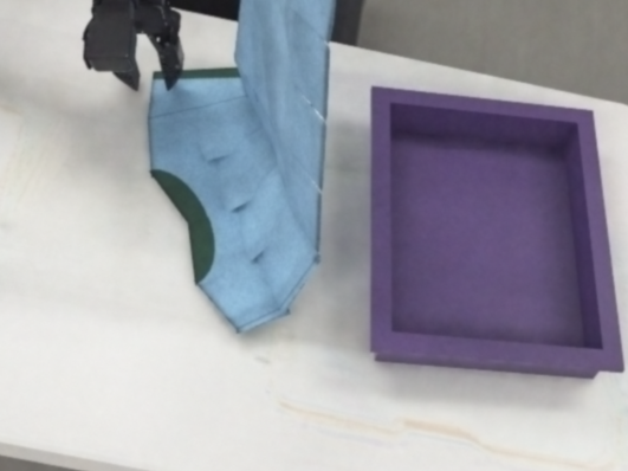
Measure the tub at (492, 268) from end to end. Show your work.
Real size ≈ 27.7 cm
Endpoints: (370, 232), (607, 232)
Apparent size = 607 − 370 = 237 px
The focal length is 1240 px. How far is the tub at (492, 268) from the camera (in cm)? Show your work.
Distance from the camera = focal length × real size ÷ apparent size = 1240 × 27.7 ÷ 237 = 144.9 cm
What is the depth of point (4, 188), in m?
1.398
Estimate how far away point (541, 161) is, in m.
1.534
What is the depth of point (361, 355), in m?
1.353
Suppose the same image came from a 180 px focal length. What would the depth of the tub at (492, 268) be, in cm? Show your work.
Distance from the camera = focal length × real size ÷ apparent size = 180 × 27.7 ÷ 237 = 21.0 cm
